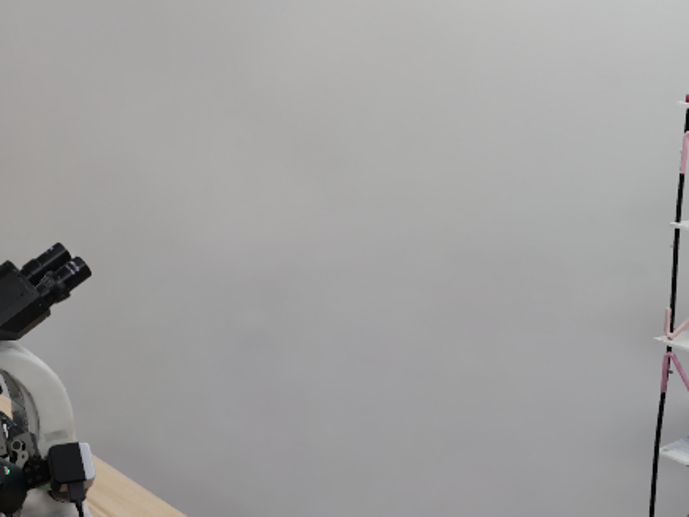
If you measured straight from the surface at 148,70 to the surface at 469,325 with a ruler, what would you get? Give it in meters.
Best guess: 0.65m.
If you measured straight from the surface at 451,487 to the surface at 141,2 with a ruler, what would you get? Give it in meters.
Best guess: 0.92m.
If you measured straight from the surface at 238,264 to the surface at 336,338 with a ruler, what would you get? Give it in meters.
Best guess: 0.20m.
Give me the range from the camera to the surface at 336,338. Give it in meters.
Looks like 2.63m.
